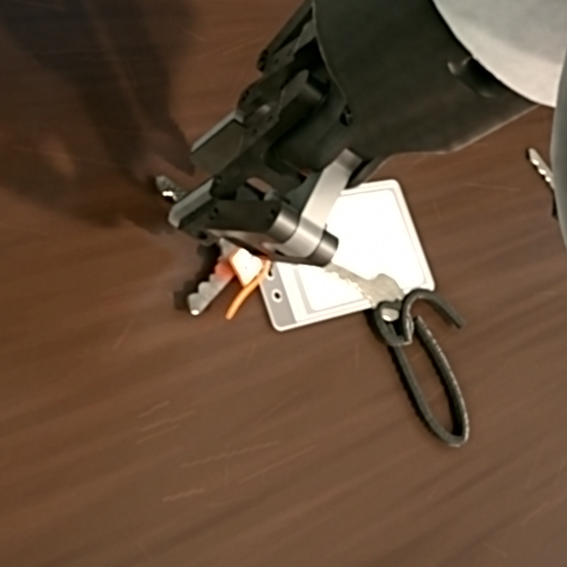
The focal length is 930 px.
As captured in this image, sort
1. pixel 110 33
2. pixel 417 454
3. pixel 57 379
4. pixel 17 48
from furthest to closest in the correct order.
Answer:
pixel 417 454 > pixel 110 33 > pixel 17 48 > pixel 57 379

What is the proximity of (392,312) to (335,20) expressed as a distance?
0.702ft

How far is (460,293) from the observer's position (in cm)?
50.5

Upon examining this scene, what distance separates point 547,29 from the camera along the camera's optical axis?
0.752 feet

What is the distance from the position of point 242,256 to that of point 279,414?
71 millimetres

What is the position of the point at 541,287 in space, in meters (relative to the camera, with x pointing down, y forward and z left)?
(0.002, 0.548, -0.150)

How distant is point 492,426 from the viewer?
1.603 feet

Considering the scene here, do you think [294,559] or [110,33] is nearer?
[294,559]

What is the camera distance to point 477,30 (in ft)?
0.777

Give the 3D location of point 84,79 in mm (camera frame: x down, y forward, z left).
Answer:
(-88, 402, 86)

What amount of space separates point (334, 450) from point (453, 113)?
0.198 m

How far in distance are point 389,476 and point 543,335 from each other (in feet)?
0.497

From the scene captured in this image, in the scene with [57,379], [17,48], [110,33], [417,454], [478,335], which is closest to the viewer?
[57,379]

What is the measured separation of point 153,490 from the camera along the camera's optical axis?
364 mm

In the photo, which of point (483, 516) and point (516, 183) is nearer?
point (483, 516)

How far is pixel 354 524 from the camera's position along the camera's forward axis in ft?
1.366

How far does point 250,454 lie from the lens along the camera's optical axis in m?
0.395

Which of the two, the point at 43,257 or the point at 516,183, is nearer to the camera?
the point at 43,257

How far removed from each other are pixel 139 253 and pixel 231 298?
4.7 cm

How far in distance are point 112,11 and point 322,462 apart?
0.225 m

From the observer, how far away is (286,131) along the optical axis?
318 millimetres

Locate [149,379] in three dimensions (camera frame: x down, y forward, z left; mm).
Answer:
(39, 377, 54)

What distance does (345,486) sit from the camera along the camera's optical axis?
0.420m
